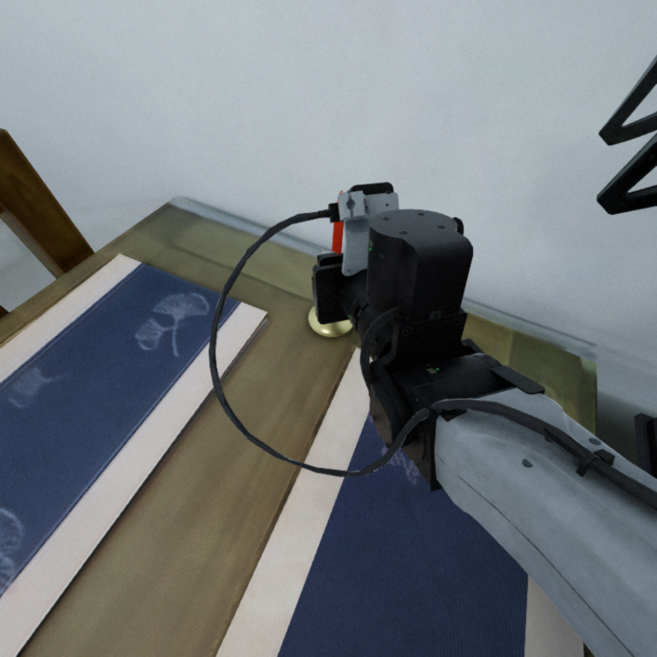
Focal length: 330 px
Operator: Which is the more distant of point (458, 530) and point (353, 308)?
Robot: point (458, 530)
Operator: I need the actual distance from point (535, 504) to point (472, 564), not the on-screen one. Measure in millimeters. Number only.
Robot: 274
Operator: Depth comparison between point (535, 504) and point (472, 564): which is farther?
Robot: point (472, 564)
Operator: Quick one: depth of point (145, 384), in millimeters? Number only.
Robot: 427
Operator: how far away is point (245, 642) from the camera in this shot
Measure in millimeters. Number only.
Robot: 286
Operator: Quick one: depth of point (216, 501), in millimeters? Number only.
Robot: 355
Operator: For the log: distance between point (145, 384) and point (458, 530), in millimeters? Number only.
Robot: 412
